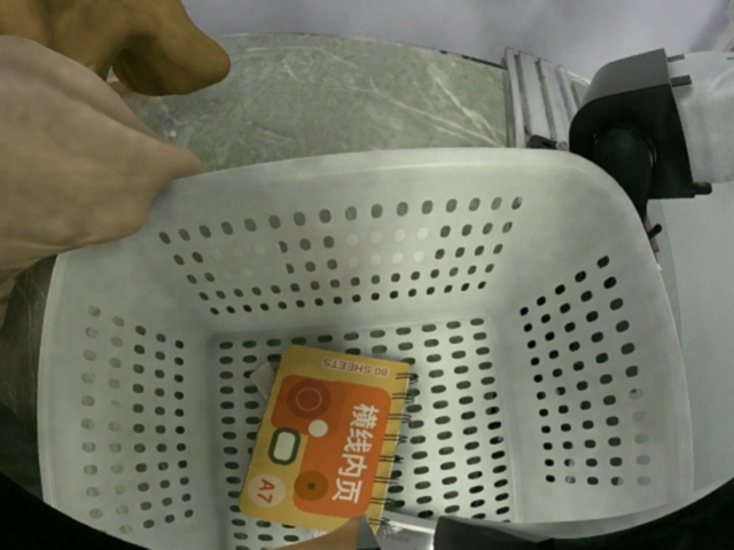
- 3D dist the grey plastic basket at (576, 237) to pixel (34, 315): 414 millimetres
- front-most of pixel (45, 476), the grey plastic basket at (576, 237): pixel (45, 476)
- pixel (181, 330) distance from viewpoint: 176 millimetres
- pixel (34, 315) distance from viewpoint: 201 millimetres
